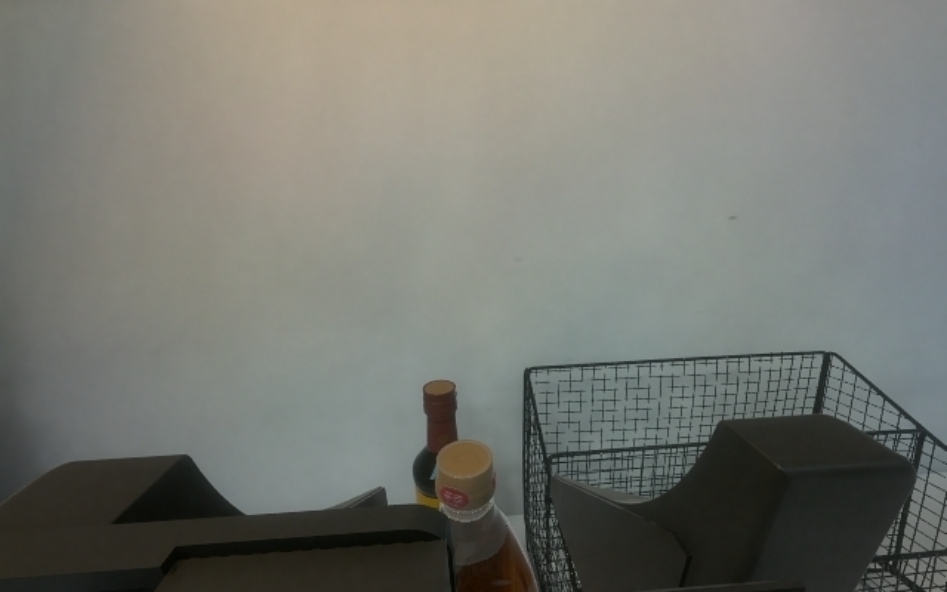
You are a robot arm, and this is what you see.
Q1. Please say whether the surface at (159, 250) lies to the right of the robot's hand. (Y/N)
A1. N

Q2. Please state the horizontal and vertical adjustment that aligns the gripper's axis with the surface at (463, 490). (in centimetres)
A2. 0.2 centimetres left; 2.6 centimetres down

Q3. Along the approach vector, what's the offset from the TCP to the surface at (463, 490) in centimetres?
A3. Around 2.1 centimetres

Q4. Does the surface at (447, 434) lie left or right of the jaws?
A4. Left

Q5. If the end effector travels 8 centimetres straight along where it's pointed, does it stop short of the surface at (447, 434)? (Y/N)
A5. Y

